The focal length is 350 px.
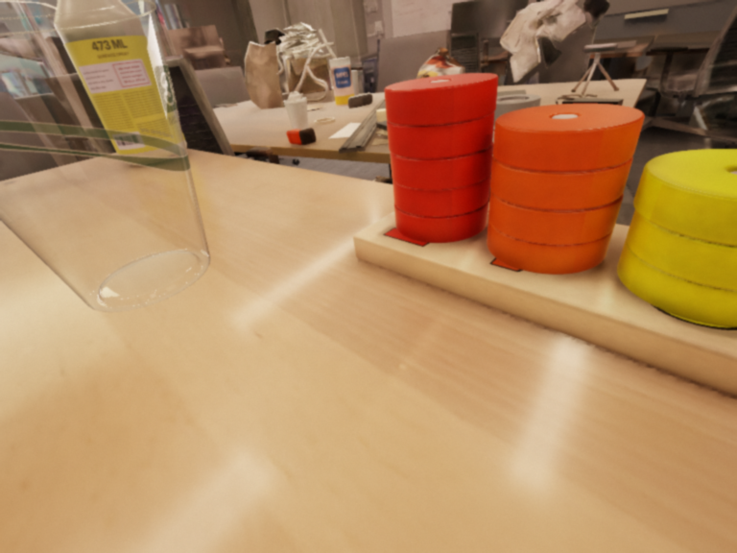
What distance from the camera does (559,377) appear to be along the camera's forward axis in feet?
0.297

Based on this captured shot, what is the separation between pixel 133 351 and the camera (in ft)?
0.389

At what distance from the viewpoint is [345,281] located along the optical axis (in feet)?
0.456

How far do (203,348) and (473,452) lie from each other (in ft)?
0.286

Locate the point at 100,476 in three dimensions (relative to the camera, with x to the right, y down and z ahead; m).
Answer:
(-0.063, 0.047, 0.082)

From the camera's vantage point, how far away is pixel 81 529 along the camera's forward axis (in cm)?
7.3

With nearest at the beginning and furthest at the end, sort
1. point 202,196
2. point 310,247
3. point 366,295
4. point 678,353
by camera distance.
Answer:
point 678,353
point 366,295
point 310,247
point 202,196

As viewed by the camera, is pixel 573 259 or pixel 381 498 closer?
pixel 381 498

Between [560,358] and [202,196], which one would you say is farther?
[202,196]

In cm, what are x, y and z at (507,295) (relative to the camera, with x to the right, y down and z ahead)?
(4.3, 0.6, 10.8)

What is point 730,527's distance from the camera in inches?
2.40

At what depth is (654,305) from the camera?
9.1 centimetres

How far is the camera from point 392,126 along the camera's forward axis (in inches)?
4.70

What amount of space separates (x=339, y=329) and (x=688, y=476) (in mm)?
88

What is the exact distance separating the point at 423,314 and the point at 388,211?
0.089 metres

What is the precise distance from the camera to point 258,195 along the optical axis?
240 mm

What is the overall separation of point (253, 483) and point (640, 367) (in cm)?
9.8
